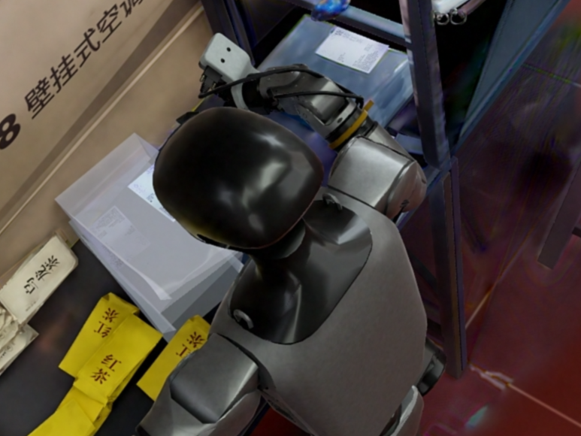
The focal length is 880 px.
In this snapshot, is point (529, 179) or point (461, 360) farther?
point (529, 179)

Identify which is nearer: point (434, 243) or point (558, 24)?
point (434, 243)

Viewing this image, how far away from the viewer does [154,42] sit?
127.7 cm

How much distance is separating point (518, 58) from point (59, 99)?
0.69 m

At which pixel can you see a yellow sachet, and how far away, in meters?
(106,369), 1.154 meters

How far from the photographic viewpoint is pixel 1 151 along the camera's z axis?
3.642 feet

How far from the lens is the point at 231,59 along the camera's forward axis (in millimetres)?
1131

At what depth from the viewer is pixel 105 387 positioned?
3.738 ft

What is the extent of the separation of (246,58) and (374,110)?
0.784 feet

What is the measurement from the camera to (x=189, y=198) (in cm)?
69.6

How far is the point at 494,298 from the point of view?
199.0 centimetres

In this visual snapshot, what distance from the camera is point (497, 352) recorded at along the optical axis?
192.0cm

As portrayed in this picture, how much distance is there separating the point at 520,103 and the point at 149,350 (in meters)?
1.43

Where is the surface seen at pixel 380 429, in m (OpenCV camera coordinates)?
(0.104, 0.244, 1.020)

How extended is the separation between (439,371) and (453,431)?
2.227ft

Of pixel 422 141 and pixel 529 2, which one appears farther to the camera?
pixel 529 2

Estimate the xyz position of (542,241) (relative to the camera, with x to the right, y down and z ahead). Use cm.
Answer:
(58.0, 5.4, 204.5)

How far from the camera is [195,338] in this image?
116.6 centimetres

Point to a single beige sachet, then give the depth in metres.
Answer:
[59, 263], 1.258 metres
